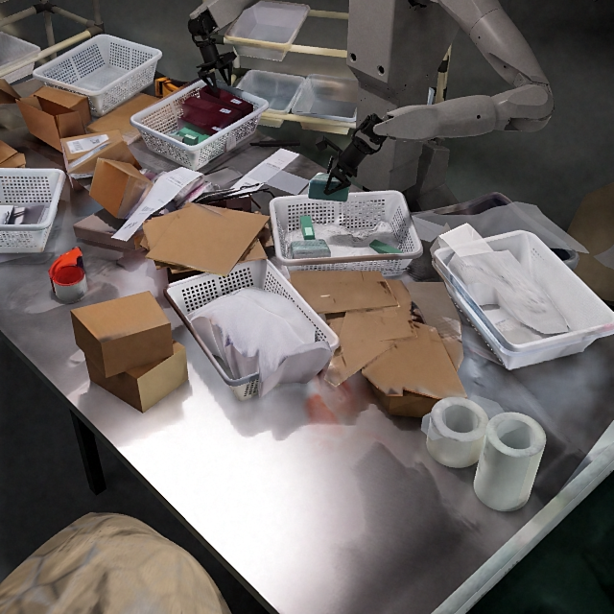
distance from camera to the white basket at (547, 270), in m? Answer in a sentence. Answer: The depth of the white basket at (547, 270) is 2.32 m.
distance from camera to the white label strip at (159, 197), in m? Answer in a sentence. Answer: The depth of the white label strip at (159, 197) is 2.49 m.
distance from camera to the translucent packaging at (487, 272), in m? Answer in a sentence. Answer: The depth of the translucent packaging at (487, 272) is 2.30 m.
